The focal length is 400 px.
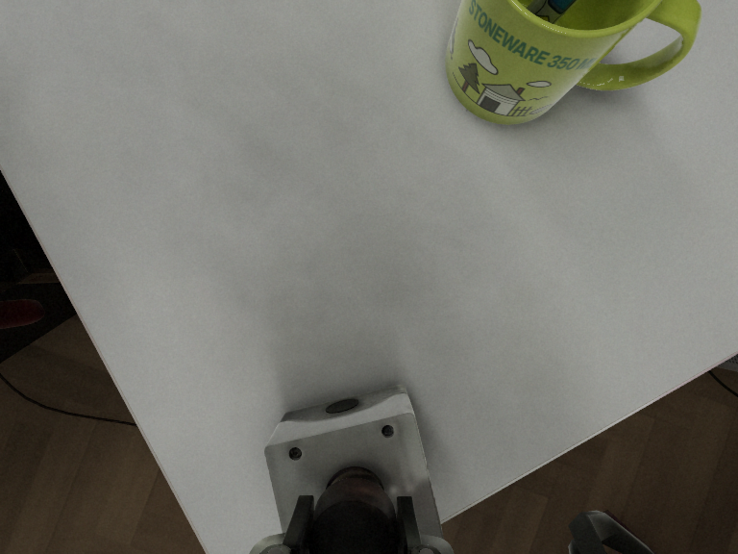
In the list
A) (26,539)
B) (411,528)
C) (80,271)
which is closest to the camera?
(411,528)

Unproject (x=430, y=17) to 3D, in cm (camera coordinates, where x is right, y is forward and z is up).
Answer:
(4.1, 26.8, 17.5)

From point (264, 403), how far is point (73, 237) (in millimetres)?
167

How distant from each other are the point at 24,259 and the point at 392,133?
0.286 metres

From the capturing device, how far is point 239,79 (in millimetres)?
266

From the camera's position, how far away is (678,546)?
0.978 m

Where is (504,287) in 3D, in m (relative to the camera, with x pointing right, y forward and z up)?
(0.090, 0.263, -0.007)

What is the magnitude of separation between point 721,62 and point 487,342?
0.248 m

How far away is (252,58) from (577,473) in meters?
1.122

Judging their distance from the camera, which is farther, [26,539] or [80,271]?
[26,539]

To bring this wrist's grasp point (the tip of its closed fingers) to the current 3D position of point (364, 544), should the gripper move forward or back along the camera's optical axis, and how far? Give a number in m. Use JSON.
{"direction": "back", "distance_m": 0.024}

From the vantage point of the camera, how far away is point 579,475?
38.57 inches

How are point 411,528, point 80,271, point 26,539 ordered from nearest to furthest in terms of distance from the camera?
point 411,528 < point 80,271 < point 26,539

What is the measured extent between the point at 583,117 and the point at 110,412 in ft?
3.717

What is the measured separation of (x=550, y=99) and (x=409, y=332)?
164 millimetres

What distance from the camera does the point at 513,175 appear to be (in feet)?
0.870

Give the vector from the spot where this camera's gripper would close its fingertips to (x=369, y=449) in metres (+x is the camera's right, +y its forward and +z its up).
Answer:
(0.007, 0.020, 0.022)

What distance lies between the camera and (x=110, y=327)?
0.854ft

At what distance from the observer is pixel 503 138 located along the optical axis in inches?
10.47

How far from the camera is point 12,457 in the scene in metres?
0.963

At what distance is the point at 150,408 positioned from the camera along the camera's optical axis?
25.9 centimetres

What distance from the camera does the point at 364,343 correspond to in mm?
261

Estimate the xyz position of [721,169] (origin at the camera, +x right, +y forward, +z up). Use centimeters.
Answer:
(23.7, 26.6, 7.2)

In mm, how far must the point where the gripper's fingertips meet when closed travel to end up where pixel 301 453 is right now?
41

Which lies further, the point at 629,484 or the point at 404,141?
the point at 629,484

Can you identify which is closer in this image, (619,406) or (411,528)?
(411,528)

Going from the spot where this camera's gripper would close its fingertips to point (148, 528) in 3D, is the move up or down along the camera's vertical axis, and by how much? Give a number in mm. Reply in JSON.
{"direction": "down", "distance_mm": 499}
